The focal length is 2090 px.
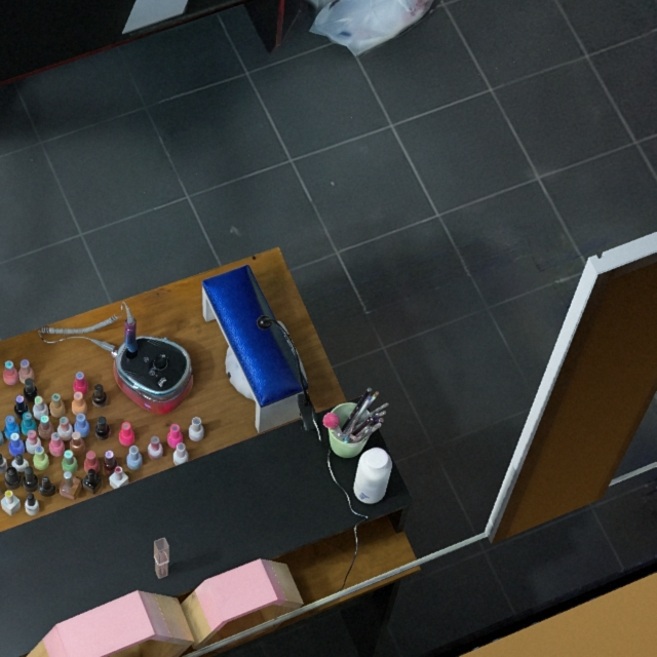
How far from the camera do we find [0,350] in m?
4.562

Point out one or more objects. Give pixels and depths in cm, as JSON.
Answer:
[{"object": "nail drill machine", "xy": [160, 373], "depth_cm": 446.0}, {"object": "white container", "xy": [376, 482], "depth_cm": 417.2}]

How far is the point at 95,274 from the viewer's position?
559.0cm

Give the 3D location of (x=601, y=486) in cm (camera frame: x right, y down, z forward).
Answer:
(56.4, 32.6, 432.1)

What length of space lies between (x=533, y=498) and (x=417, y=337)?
143.3 centimetres

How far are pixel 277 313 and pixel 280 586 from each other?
71.7 cm

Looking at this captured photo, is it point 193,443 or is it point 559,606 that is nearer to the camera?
point 193,443

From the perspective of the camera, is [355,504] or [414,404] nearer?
[355,504]

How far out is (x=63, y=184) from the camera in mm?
5704

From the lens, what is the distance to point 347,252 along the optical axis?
5.671 m

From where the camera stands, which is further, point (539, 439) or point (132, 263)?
point (132, 263)

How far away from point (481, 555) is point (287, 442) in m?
1.146

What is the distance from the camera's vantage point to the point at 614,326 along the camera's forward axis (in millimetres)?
3505

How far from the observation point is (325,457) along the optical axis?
4317 mm

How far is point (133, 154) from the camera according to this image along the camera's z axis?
5761 mm

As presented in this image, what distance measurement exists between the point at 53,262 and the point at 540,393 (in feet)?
7.233

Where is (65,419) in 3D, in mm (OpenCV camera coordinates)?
(-558, 192, 4419)

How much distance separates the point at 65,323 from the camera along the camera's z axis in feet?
15.093
